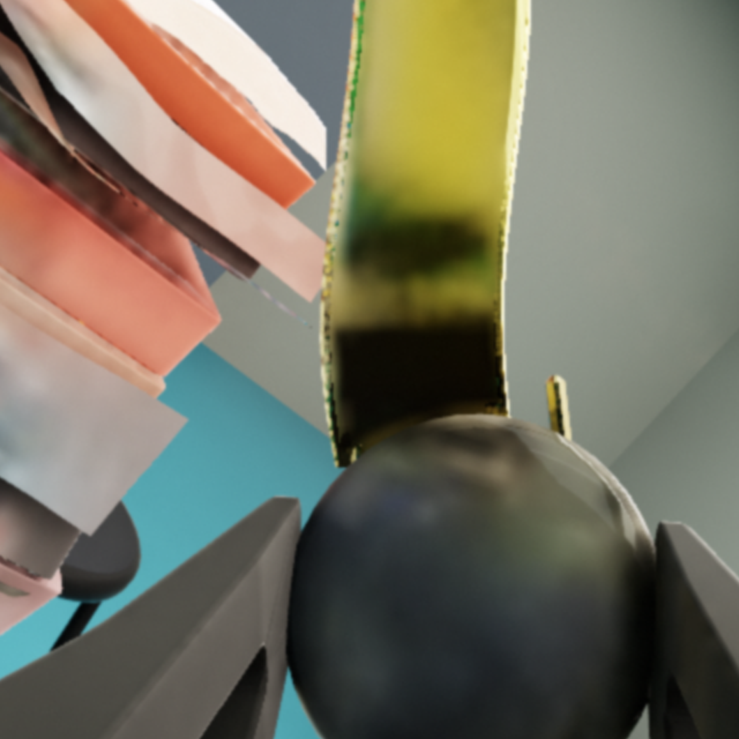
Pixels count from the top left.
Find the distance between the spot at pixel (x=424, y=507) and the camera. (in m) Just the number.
0.110
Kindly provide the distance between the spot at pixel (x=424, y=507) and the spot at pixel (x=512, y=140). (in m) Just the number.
0.039
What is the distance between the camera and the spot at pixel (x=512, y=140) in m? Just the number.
0.106
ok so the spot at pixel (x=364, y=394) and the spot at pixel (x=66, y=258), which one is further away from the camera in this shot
spot at pixel (x=66, y=258)
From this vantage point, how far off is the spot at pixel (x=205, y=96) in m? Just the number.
0.414
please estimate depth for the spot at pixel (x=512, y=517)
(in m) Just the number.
0.109
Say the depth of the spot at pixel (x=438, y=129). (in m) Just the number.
0.107
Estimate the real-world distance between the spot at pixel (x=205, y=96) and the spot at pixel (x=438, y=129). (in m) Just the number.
0.327
